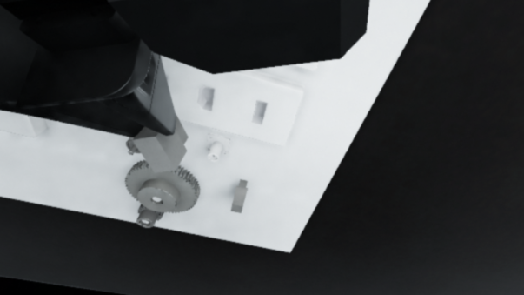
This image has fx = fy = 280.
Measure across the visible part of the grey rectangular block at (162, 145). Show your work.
Actual size ≈ 2.7 cm
Opposite edges: (144, 158), (185, 131)
Size in the image = √((185 - 144)² + (158 - 131)²) = 49 px
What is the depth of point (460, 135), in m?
0.23
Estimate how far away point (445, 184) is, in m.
0.26
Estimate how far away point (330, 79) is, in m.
0.19
